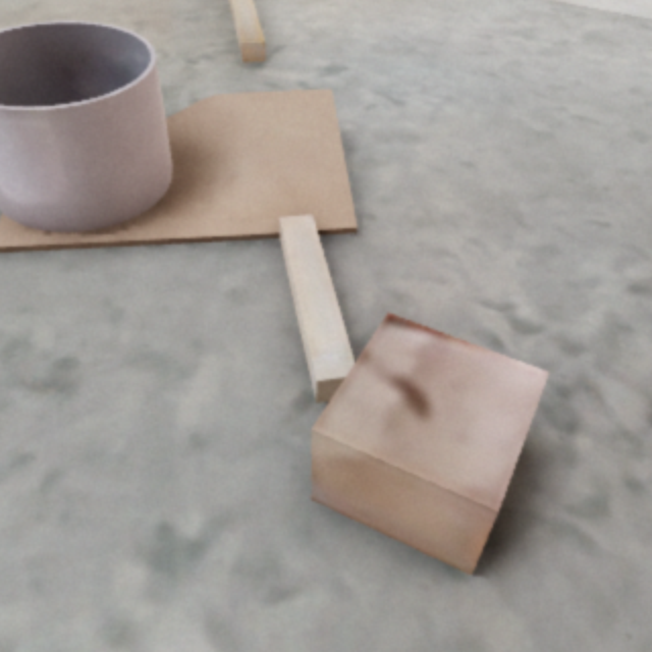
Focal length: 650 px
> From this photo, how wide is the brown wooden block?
Around 0.051m across.
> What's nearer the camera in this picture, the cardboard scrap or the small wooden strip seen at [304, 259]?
I'd say the small wooden strip.
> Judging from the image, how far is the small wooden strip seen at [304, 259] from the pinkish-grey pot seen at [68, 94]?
Best guess: 0.149m.
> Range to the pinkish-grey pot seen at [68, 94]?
I'd say 0.306m.
